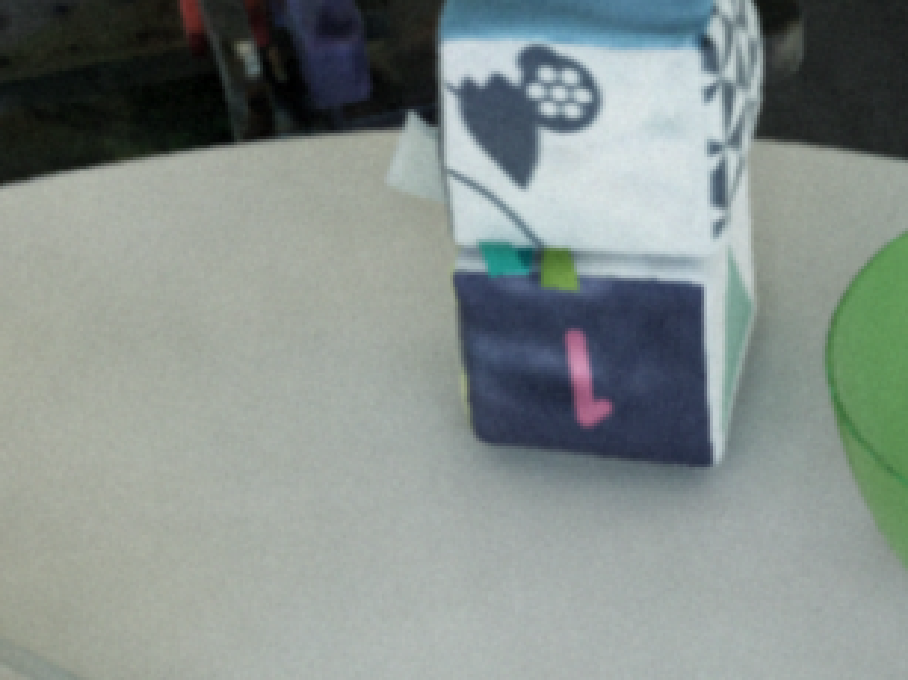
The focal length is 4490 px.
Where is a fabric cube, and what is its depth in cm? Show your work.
Location: (625, 25)
Endpoints: (438, 89), (762, 81)
Size in the image = √((762 - 438)² + (89 - 81)²) = 324 px
True size ≈ 9.9 cm
Depth = focal length · true size / size in the image = 4490 · 9.9 / 324 = 137.2 cm
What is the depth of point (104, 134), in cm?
160.1
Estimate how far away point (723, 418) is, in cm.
136.1
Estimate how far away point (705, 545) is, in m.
1.338
